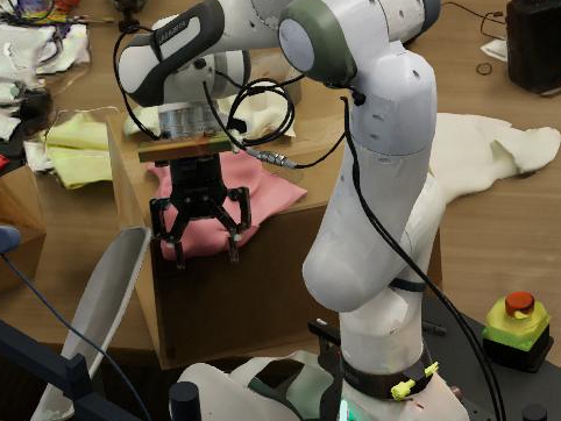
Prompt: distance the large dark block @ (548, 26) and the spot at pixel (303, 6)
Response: 1.40 meters

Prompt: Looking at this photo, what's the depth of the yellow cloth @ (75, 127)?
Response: 4.46 meters

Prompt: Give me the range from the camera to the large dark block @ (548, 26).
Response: 4.52 meters

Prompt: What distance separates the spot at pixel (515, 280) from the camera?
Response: 4.17 meters

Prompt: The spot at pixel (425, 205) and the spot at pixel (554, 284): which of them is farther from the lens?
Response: the spot at pixel (554, 284)

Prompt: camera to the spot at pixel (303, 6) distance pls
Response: 3.20 meters

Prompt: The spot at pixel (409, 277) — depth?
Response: 3.47 meters

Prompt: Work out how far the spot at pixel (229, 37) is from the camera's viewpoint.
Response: 3.39 meters

